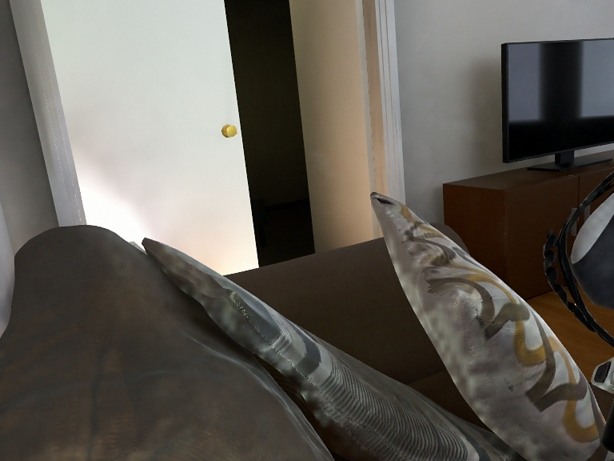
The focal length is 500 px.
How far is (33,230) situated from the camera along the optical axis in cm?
184.5

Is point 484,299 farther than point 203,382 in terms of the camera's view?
Yes

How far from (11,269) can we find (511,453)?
5.330 feet

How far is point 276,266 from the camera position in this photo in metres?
1.002

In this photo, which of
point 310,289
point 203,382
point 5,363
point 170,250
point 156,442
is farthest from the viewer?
point 310,289

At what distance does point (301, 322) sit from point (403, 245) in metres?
0.273

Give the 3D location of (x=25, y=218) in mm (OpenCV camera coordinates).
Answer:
(-1037, -46, 1825)

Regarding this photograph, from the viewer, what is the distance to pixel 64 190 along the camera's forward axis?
1.853 m

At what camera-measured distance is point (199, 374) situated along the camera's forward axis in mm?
382

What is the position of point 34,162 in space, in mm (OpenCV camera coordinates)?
(-994, -247, 1812)

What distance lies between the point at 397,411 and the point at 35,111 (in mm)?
1686

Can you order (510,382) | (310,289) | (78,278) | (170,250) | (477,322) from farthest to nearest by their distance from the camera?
(310,289) > (170,250) > (510,382) > (477,322) > (78,278)

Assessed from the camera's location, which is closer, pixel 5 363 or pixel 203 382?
pixel 203 382

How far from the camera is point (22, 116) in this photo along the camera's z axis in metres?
1.772

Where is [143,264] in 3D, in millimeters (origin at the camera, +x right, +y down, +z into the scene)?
(-214, 44, 649)

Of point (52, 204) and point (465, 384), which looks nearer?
point (465, 384)

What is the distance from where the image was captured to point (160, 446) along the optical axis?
293mm

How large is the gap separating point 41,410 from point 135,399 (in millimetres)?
57

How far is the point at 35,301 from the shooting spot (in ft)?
1.700

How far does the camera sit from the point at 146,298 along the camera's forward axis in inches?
19.99

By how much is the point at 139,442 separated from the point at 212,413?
0.056m

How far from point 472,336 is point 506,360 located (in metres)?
0.075

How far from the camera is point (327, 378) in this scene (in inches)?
22.29
